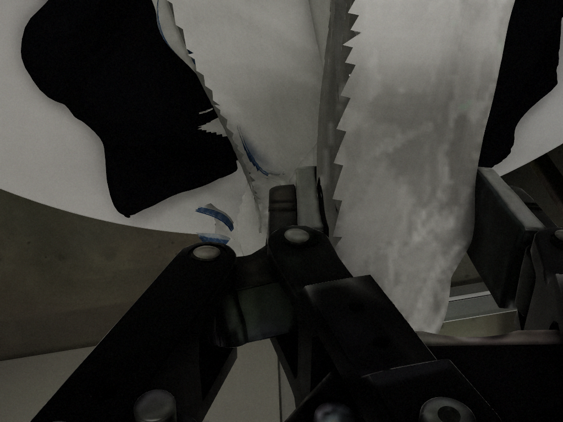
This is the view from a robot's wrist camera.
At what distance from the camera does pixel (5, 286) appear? approximately 1410 millimetres
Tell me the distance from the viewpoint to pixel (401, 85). approximately 127 millimetres
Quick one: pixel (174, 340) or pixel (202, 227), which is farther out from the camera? pixel (202, 227)
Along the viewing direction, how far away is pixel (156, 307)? approximately 102 millimetres
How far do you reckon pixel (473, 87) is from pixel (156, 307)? approximately 86 millimetres
